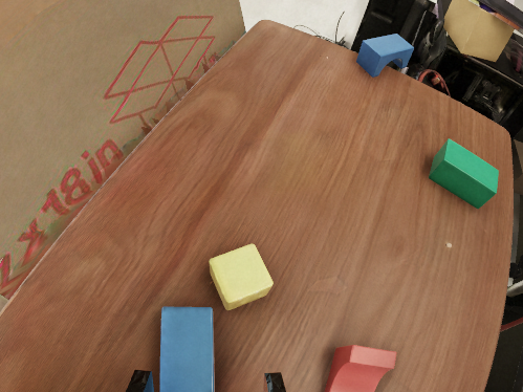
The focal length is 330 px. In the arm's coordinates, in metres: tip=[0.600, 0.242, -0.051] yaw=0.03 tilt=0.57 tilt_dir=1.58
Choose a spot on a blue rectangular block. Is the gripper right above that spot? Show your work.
Blue rectangular block: pixel (186, 360)
Spot straight below the gripper: (210, 382)
Gap right in the image ≈ -0.014 m
Gap up in the image ≈ 0.012 m
Image right, in the arm's axes = (cos(yaw), sin(yaw)) = (cos(0.03), sin(0.03)) = (1.000, 0.030)
Image up, in the arm's axes = (-sin(yaw), cos(yaw)) = (-0.030, 1.000)
Move = gap right · image right + gap up · image up = -0.014 · (1.000, 0.030) + 0.012 · (-0.030, 1.000) = (-0.014, 0.012) m
New position = tip + move = (0.600, 0.242) + (-0.014, 0.012) = (0.586, 0.254) m
Distance to move = √((-0.014)² + 0.012²) = 0.018 m
Lined up (within 0.02 m)? 0.018 < 0.02, so yes
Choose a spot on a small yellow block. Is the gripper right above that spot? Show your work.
Small yellow block: pixel (241, 265)
Spot straight below the gripper: (210, 382)
Gap right in the image ≈ 0.017 m
Gap up in the image ≈ 0.067 m
Image right, in the arm's axes = (cos(yaw), sin(yaw)) = (cos(0.03), sin(0.03)) = (1.000, 0.030)
Image up, in the arm's axes = (-sin(yaw), cos(yaw)) = (-0.030, 1.000)
Move = gap right · image right + gap up · image up = 0.017 · (1.000, 0.030) + 0.067 · (-0.030, 1.000) = (0.015, 0.068) m
New position = tip + move = (0.600, 0.242) + (0.015, 0.068) = (0.615, 0.310) m
Distance to move = √(0.015² + 0.068²) = 0.070 m
Lined up (within 0.02 m)? 0.070 ≥ 0.02, so no
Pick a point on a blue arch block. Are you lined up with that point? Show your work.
Blue arch block: pixel (375, 47)
Spot straight below the gripper: (210, 382)
Gap right in the image ≈ 0.165 m
Gap up in the image ≈ 0.280 m
Image right, in the arm's axes = (cos(yaw), sin(yaw)) = (cos(0.03), sin(0.03)) = (1.000, 0.030)
Image up, in the arm's axes = (-sin(yaw), cos(yaw)) = (-0.030, 1.000)
Move = gap right · image right + gap up · image up = 0.165 · (1.000, 0.030) + 0.280 · (-0.030, 1.000) = (0.157, 0.285) m
New position = tip + move = (0.600, 0.242) + (0.157, 0.285) = (0.757, 0.527) m
Distance to move = √(0.157² + 0.285²) = 0.325 m
Lined up (within 0.02 m)? 0.325 ≥ 0.02, so no
